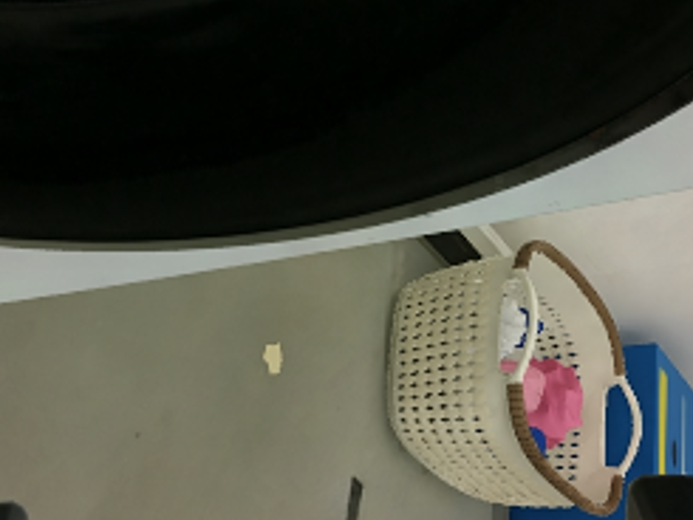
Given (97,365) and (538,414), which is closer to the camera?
(97,365)

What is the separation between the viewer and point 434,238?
163.9cm

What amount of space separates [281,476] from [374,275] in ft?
0.93

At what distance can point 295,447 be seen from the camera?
1.35 metres

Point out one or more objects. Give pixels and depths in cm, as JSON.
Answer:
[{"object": "basket", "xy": [595, 374], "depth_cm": 170.0}]

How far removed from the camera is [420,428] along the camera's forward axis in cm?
148.6

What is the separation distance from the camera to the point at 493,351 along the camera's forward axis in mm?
1451

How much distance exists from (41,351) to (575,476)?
0.77m

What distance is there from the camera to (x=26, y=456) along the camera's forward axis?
1034 millimetres

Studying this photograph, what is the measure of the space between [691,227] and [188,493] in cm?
65.7

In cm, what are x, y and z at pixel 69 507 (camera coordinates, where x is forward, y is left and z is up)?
(106.7, 19.4, -17.3)

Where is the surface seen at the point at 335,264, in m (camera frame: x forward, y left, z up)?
(1.463, 0.011, -0.004)

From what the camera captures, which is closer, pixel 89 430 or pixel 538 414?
pixel 89 430

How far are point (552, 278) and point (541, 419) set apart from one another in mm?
150

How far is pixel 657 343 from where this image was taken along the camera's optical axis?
1.85 meters

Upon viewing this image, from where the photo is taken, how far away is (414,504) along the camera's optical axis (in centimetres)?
154.4

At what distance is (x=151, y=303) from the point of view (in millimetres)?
1186
